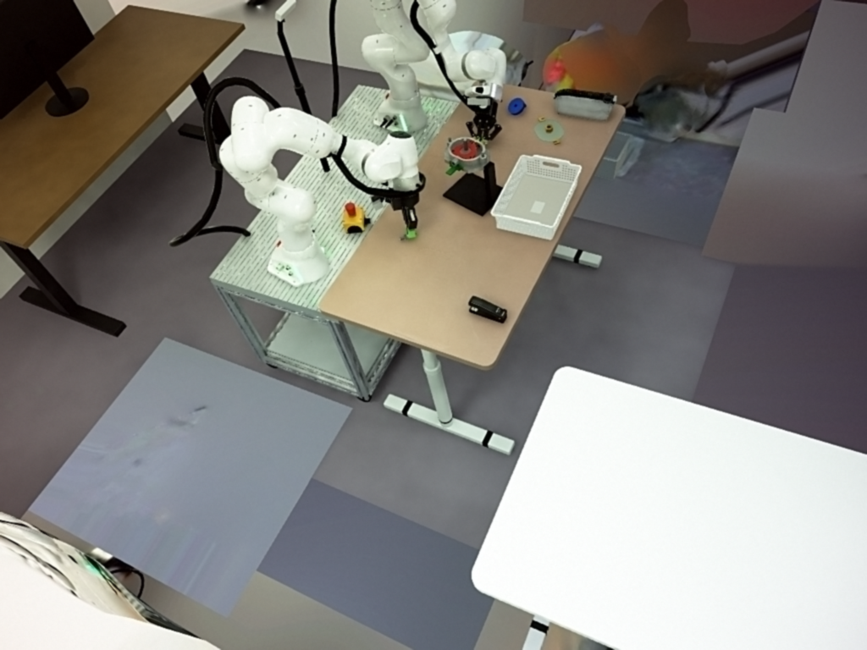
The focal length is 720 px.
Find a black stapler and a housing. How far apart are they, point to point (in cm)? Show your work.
Black stapler: pixel (477, 309), depth: about 218.3 cm
Housing: pixel (466, 162), depth: about 231.0 cm
Offset in the image plane: about 47.3 cm
Depth offset = 231.0 - 218.3 = 12.7 cm
Distance = sqrt(offset in the image plane^2 + depth offset^2) = sqrt(47.3^2 + 12.7^2) = 49.0 cm
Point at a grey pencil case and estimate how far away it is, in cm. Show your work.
Position in the image: (573, 98)
Opposite edges: (554, 102), (612, 107)
Span in pixels = sqrt((612 - 554)^2 + (107 - 102)^2) = 58 px
Actual span: about 21.1 cm
Distance from the camera = focal length * actual span / span in pixels = 720 * 21.1 / 58 = 261.9 cm
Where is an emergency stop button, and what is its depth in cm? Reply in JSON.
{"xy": [355, 225], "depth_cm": 260.4}
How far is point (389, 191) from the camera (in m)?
2.223
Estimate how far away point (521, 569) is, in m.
1.741
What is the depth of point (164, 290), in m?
3.514
